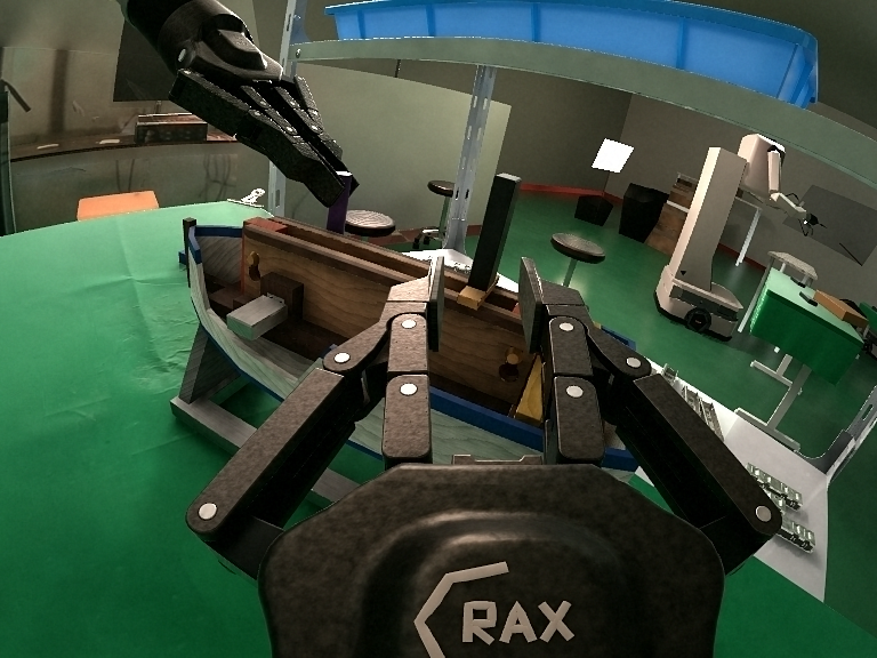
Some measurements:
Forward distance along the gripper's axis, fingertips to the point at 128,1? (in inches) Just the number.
6.0
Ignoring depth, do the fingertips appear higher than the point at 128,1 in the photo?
Nope
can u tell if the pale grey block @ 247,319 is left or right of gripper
left
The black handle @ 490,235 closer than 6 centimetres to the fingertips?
Yep
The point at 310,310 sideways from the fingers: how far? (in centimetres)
left: 9.1
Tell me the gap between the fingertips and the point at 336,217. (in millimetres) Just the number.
121
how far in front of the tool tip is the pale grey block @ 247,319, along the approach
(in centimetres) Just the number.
1.3
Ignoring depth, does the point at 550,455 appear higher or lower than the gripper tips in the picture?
Lower
